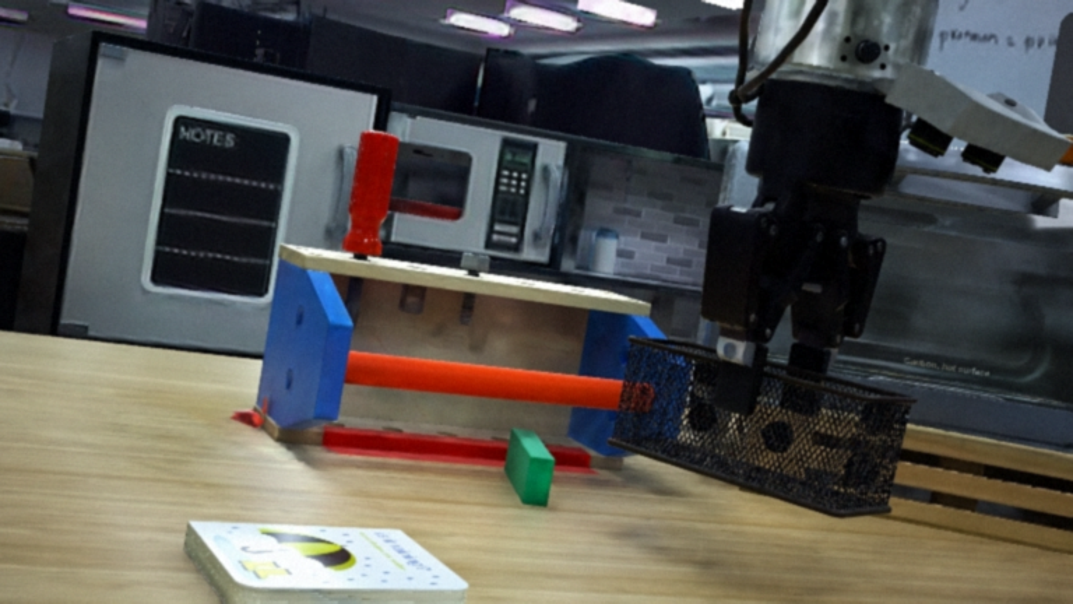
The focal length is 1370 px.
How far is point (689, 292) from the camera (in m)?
1.78
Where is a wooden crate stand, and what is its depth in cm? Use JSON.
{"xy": [932, 460], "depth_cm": 120.7}
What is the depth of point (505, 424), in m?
0.99
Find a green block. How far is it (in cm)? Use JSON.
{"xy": [520, 467], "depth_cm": 83.1}
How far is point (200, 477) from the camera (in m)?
0.74
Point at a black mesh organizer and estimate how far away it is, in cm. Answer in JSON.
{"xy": [883, 411], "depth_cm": 68.2}
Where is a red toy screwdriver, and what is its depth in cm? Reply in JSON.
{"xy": [362, 236], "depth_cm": 88.0}
